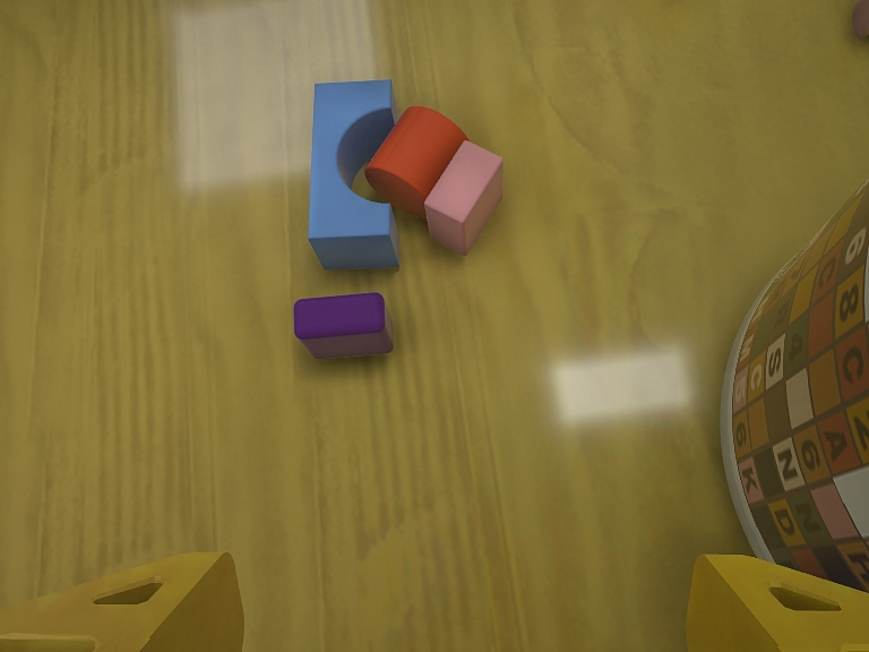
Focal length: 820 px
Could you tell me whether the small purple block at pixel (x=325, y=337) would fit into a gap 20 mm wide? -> No.
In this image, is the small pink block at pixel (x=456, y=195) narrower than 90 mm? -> Yes.
